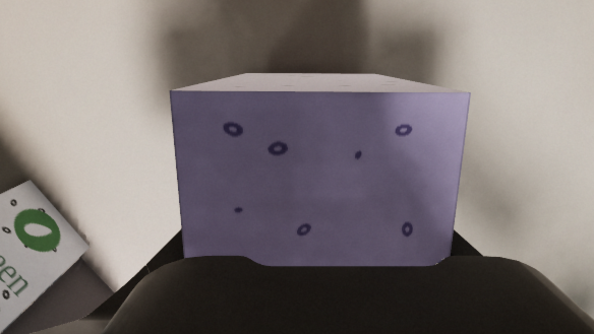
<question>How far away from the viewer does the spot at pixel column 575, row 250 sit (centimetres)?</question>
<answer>29.9</answer>
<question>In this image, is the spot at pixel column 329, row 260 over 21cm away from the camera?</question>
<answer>no</answer>
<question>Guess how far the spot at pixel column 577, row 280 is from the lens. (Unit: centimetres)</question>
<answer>30.7</answer>
